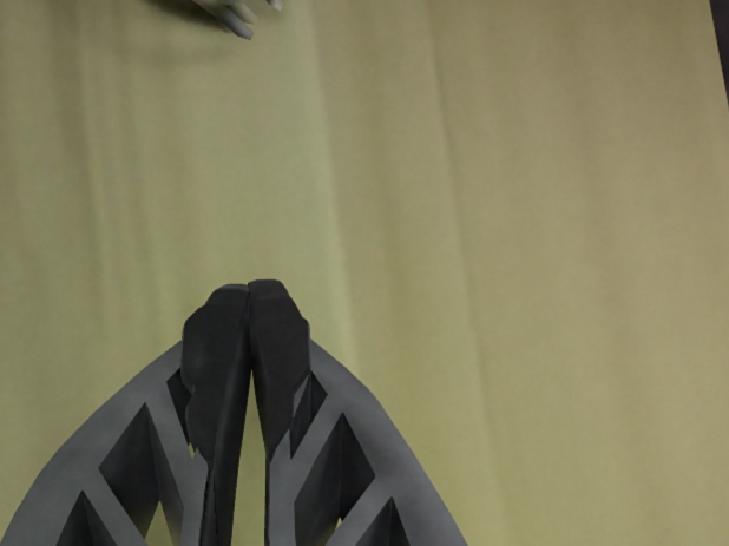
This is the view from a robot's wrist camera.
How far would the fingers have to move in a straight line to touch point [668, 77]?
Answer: roughly 15.2 cm
